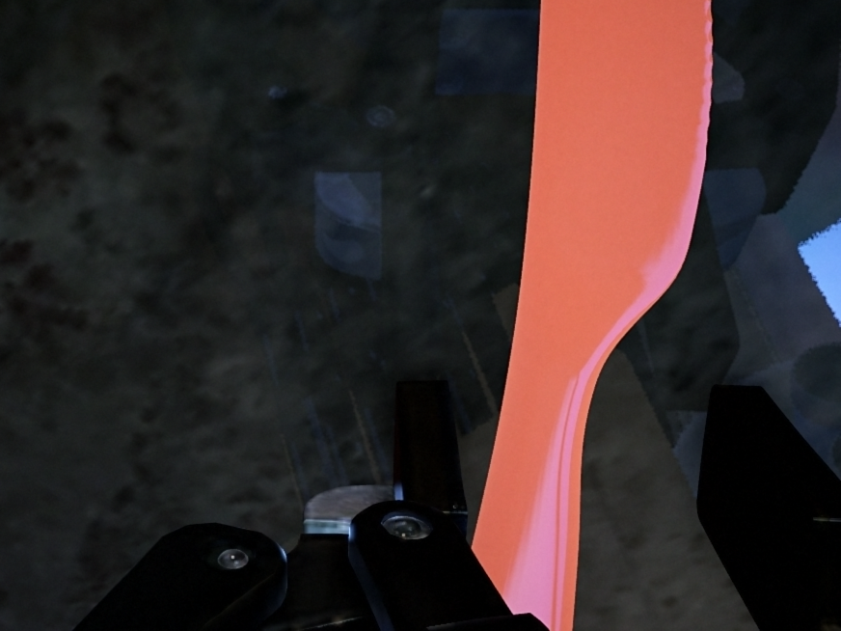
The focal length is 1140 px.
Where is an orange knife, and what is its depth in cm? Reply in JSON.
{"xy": [609, 92], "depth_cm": 13.8}
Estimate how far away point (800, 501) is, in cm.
13.2
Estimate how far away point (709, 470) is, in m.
0.163
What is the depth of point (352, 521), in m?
0.121
